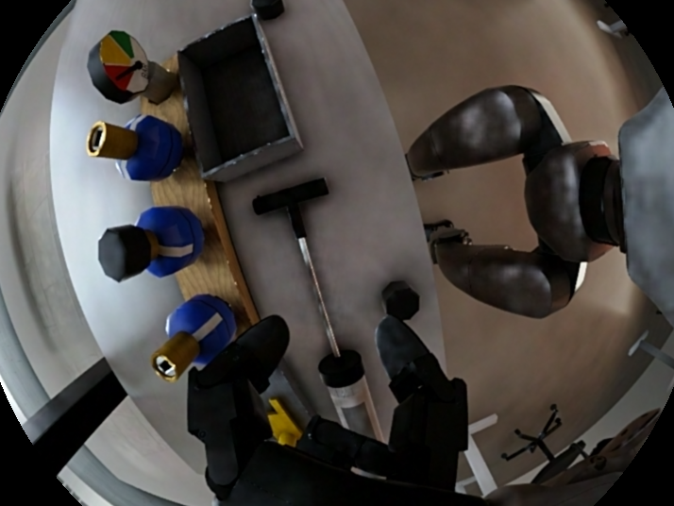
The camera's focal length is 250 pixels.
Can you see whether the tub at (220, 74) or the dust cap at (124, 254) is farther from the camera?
The tub.
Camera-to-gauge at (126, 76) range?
9.8 centimeters.
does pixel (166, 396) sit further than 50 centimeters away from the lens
No.
